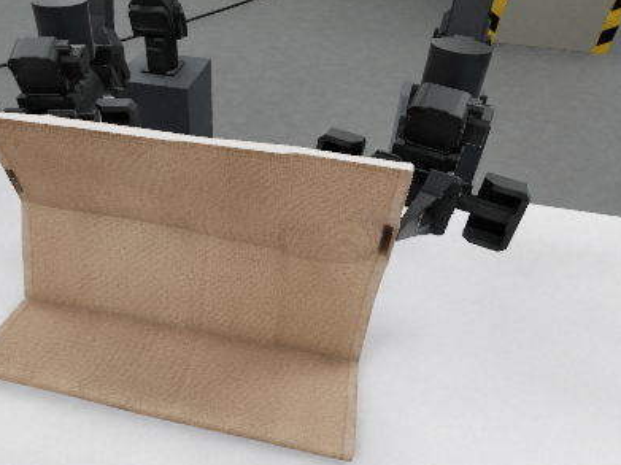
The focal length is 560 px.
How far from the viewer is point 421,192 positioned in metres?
0.486

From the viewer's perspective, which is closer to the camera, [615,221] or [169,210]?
[169,210]

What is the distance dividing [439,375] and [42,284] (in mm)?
387

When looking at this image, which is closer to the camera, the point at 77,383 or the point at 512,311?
the point at 77,383

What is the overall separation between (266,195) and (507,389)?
0.928 feet

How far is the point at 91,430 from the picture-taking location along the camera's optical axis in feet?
1.419

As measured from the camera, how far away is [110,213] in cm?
48.4

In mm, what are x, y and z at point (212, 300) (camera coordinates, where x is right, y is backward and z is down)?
(-91, -504, 63)

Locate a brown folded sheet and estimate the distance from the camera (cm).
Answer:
(185,246), 49.0 cm

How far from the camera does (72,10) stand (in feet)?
1.819

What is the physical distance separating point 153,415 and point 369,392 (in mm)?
189

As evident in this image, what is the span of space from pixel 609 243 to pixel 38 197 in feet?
2.085

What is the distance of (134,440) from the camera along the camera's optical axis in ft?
1.413

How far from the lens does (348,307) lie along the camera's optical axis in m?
0.483

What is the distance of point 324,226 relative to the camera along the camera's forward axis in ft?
1.434

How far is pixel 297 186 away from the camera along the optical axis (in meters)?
0.415

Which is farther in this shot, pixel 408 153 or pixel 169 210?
pixel 408 153

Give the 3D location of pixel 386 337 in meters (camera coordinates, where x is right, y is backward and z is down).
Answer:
(0.073, -0.548, 0.103)
